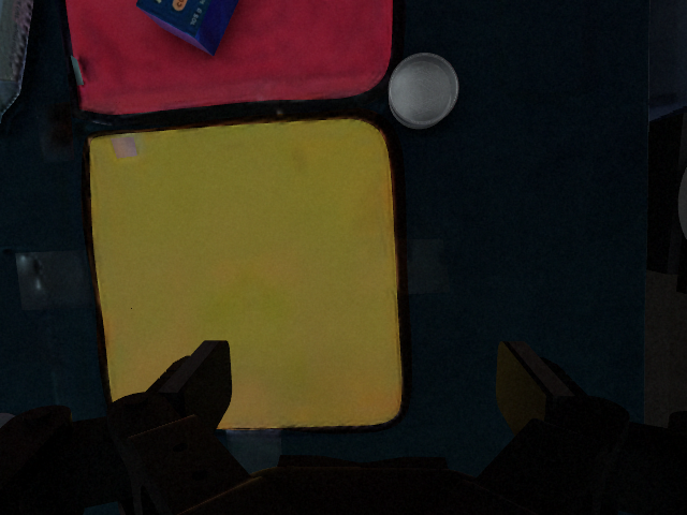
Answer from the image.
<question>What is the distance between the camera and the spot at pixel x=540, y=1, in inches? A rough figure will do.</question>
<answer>15 inches</answer>
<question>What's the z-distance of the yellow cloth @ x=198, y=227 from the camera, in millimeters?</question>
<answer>420 millimeters</answer>
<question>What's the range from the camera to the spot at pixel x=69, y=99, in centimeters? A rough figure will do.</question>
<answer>42 centimeters</answer>
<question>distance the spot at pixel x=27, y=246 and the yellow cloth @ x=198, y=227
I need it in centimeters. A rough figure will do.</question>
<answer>17 centimeters</answer>
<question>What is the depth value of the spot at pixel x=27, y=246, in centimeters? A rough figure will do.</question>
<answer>44 centimeters</answer>
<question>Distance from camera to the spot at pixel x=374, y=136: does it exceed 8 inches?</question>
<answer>yes</answer>
